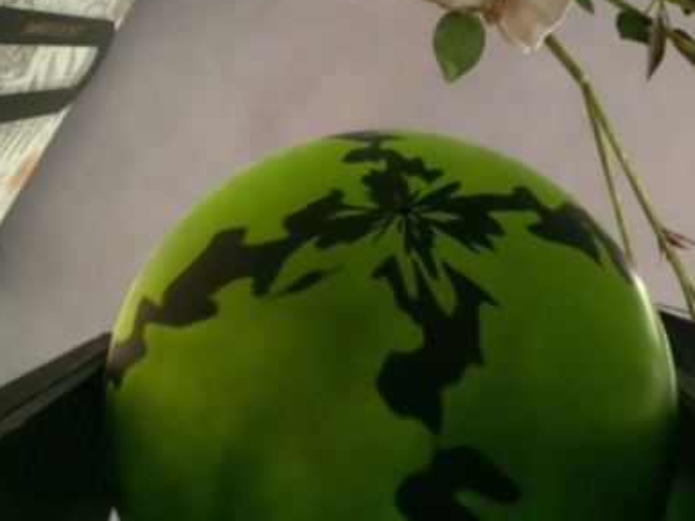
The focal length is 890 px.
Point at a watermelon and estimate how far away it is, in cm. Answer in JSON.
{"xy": [527, 441], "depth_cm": 10.2}
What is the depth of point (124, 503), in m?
0.115
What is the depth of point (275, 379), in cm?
10.1
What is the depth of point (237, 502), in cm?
10.1
